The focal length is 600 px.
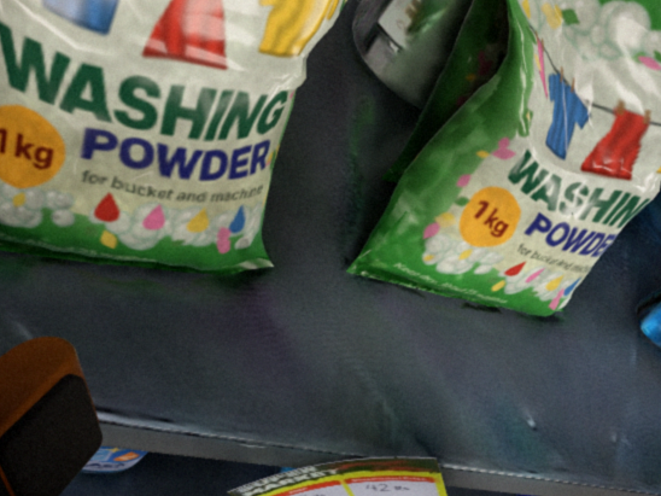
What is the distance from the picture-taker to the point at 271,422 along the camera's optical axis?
0.28 metres

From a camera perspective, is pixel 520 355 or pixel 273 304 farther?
pixel 520 355

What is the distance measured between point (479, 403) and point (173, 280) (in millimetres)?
183

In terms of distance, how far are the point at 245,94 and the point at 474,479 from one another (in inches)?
9.36

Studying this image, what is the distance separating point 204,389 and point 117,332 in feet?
0.15

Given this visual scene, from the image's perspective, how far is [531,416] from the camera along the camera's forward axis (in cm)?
35.4

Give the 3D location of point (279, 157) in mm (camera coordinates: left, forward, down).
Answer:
(32, 373, -56)

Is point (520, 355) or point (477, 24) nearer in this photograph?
point (477, 24)

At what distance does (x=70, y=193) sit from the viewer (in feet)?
0.75

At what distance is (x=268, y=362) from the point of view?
11.56 inches

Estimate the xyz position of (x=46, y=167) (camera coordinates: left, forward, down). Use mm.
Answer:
(104, 221, -30)

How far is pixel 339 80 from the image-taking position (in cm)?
44.4

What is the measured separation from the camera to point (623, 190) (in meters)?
0.32

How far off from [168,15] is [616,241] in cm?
41.8

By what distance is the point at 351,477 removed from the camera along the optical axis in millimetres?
310

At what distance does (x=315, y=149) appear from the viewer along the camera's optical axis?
1.287 ft

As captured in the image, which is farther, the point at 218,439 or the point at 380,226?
the point at 380,226
